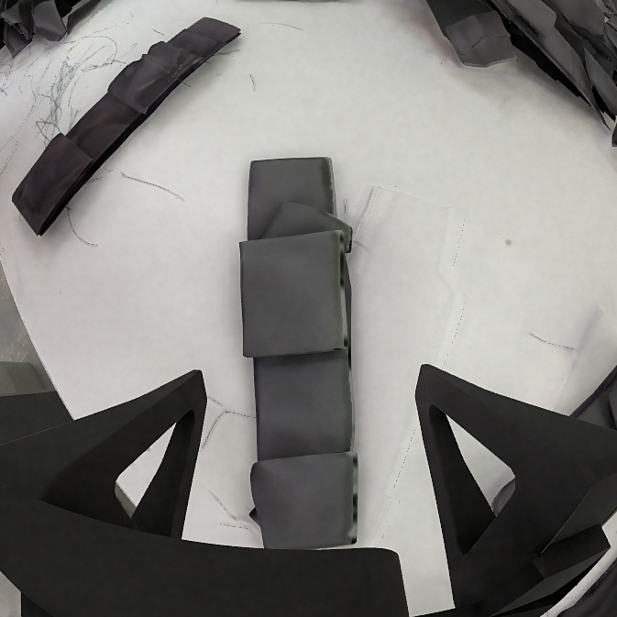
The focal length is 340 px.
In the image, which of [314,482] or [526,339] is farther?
[526,339]

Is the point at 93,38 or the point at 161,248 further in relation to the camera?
the point at 93,38

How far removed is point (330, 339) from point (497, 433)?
0.301 ft

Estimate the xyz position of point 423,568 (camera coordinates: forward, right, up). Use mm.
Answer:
(148, 65, -149)

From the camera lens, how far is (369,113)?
182 mm

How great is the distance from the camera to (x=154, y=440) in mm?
74

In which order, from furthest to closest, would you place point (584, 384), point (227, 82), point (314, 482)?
point (227, 82) > point (584, 384) > point (314, 482)

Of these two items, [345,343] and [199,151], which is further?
[199,151]

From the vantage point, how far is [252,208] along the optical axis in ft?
0.551

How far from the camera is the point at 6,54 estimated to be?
20.0 cm

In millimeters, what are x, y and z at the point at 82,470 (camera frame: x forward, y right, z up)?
(46, -39, -29)

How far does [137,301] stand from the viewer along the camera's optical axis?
0.166 metres

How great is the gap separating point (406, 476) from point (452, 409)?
0.308 feet

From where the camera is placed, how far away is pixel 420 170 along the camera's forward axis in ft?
0.580

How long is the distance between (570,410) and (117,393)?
262mm

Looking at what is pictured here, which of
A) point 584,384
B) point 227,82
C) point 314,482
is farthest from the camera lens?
point 227,82

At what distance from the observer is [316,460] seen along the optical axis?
0.138m

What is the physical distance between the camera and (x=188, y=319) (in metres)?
0.165

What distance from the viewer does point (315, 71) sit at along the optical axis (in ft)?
0.611

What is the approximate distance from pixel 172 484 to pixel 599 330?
245 millimetres

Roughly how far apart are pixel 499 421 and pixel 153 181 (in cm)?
19.9

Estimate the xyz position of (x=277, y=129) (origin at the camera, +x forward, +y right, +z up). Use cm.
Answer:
(18.0, -1.8, 10.4)

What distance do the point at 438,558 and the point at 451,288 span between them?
0.508ft
